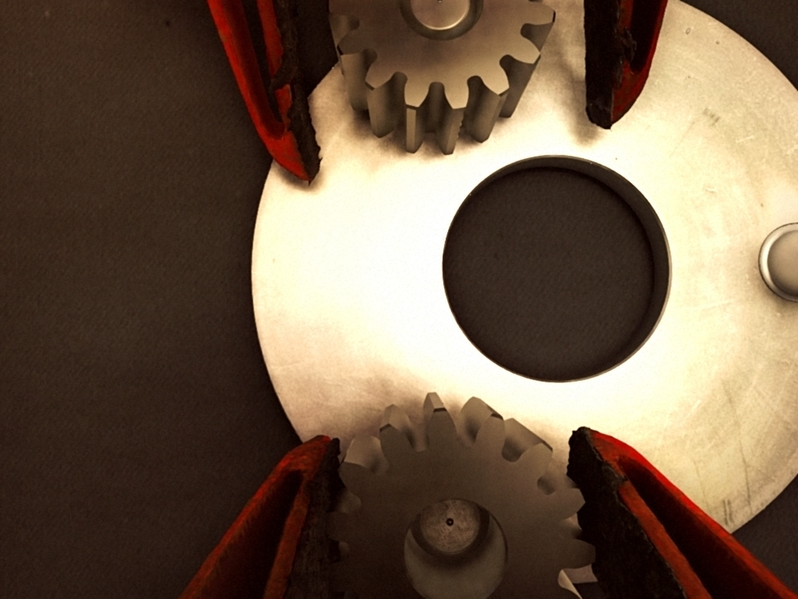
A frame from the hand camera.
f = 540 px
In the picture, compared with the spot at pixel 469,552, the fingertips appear higher.
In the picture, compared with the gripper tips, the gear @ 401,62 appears higher.
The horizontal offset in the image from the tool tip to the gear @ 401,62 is 0.8 centimetres left.
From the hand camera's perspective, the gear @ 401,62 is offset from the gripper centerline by 6.8 centimetres up.
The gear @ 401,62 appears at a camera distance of 10.0 centimetres.
